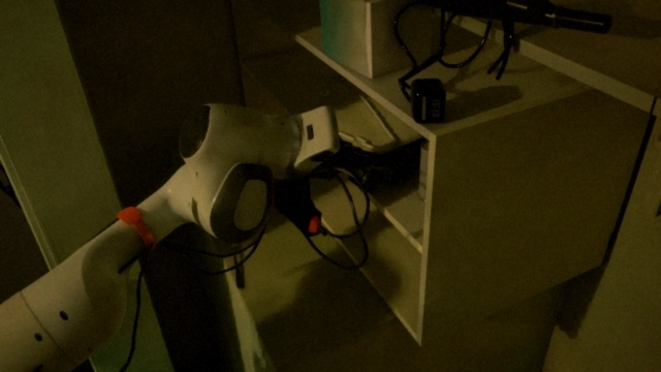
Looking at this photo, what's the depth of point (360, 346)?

933mm

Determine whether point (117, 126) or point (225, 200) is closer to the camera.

point (225, 200)

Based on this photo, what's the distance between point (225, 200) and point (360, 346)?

387mm

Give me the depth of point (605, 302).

1052mm

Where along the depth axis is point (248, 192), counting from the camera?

708mm

